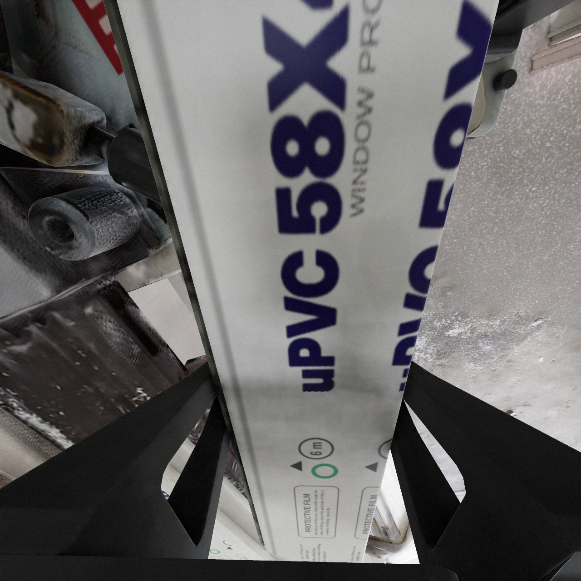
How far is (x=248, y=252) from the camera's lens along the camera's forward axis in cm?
5.6

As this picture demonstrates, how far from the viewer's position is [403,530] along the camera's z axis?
104.5 cm

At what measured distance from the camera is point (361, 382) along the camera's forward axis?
7.4 centimetres

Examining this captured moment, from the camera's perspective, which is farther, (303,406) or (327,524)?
(327,524)

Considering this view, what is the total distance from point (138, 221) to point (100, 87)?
8.8 cm

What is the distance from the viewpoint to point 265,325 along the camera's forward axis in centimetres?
6.5

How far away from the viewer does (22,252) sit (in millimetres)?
152

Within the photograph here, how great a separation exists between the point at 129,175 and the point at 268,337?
13.9 cm

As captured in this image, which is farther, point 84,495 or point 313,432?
point 313,432

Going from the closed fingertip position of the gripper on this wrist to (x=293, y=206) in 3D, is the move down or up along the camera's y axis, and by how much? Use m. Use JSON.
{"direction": "up", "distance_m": 0.044}

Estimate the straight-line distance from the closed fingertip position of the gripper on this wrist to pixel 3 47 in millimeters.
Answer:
214

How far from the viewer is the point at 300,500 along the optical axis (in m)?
0.112

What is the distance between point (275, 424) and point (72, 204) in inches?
6.48

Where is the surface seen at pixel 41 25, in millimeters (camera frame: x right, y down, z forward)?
(-151, -161, 154)

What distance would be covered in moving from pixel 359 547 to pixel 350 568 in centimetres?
15.0

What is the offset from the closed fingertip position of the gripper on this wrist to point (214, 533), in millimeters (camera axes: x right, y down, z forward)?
(-73, 184, 107)

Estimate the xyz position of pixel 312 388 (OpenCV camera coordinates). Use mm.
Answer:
(7, 29, 76)

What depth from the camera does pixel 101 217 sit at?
15.8 centimetres

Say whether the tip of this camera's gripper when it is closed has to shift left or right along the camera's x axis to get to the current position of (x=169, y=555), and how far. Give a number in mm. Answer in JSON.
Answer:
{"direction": "left", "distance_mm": 34}

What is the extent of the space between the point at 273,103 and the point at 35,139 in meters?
0.160

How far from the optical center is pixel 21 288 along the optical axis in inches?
6.12

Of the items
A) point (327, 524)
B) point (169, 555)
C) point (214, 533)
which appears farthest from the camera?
point (214, 533)

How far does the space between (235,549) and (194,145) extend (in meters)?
0.331

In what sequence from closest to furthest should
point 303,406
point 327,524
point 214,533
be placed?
point 303,406, point 327,524, point 214,533

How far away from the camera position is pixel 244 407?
8.2cm

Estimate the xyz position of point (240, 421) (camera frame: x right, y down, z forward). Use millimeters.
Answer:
(-17, 44, 85)
